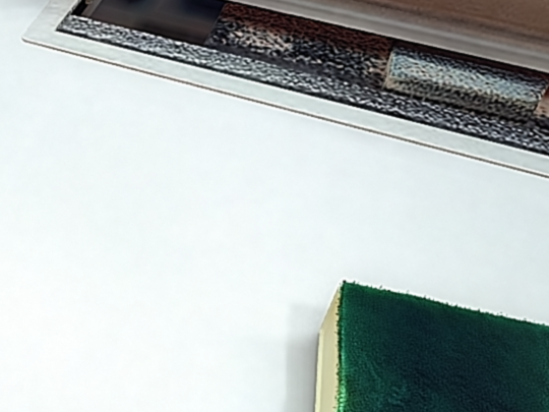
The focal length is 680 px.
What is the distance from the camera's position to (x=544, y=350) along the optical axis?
230mm

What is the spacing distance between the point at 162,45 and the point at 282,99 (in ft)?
0.233

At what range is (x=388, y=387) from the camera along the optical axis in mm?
210

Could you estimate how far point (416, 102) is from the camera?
352 mm

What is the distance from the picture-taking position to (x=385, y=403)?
0.206 metres

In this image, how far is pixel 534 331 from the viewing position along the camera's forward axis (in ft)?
0.768

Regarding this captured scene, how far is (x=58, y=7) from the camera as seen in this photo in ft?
1.173

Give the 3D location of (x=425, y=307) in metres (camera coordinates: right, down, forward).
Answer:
(0.046, 0.033, 0.231)

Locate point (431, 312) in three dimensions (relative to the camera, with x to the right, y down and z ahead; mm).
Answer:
(48, 34, 231)

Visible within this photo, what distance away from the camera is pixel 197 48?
1.165ft

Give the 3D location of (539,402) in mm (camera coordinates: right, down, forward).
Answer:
(75, 58, 218)

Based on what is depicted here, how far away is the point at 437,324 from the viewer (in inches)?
8.98

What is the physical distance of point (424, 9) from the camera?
0.406m
